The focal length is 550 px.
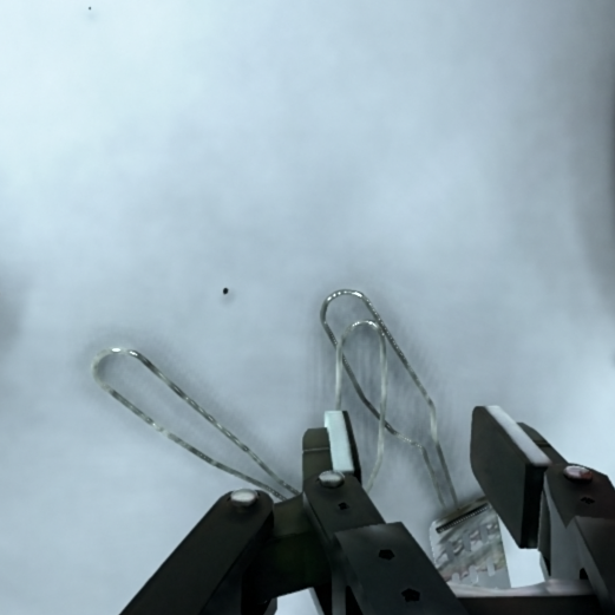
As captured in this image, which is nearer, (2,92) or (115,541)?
(2,92)

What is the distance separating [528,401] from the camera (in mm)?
214

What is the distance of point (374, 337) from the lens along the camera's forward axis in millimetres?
189

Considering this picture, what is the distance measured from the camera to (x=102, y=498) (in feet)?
0.608

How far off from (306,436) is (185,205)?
0.074 meters

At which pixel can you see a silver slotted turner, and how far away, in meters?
(494,549), 0.233 meters

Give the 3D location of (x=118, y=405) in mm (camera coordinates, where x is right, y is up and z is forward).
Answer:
(-61, -32, 176)

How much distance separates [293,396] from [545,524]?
91mm

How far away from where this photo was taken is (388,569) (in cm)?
8.4

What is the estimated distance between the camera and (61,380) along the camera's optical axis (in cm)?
16.9

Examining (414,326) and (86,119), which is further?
(414,326)

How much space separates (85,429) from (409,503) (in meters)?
0.125

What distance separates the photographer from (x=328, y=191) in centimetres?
16.9

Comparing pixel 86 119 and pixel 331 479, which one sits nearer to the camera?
pixel 331 479

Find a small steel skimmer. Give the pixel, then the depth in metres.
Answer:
(378, 328), 0.178 metres

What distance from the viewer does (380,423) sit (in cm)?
19.2

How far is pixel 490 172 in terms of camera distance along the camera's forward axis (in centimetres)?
17.9

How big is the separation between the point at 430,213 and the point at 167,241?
3.27 inches

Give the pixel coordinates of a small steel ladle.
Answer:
(183, 443)

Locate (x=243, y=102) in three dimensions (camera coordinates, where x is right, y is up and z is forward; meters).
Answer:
(-0.018, 0.057, 0.155)
